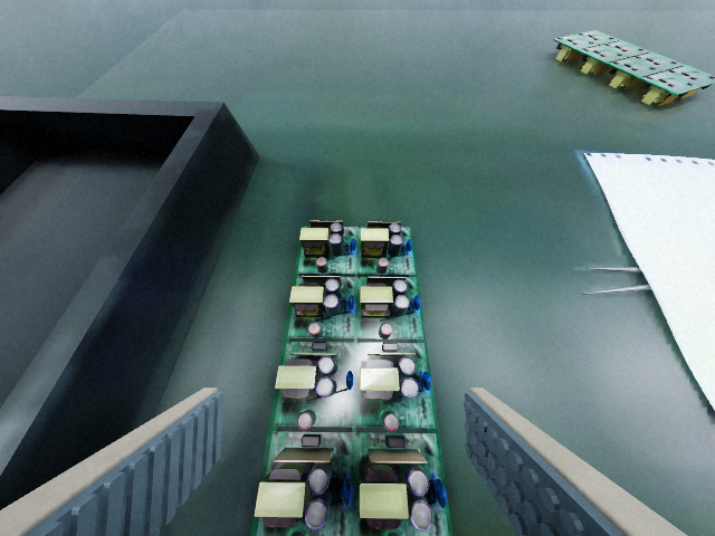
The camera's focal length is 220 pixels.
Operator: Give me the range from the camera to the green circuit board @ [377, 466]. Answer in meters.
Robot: 0.089
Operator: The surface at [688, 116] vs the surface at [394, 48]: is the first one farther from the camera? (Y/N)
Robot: N
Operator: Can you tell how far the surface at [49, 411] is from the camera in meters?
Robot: 0.070
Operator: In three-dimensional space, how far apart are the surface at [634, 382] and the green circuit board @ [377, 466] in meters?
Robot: 0.135
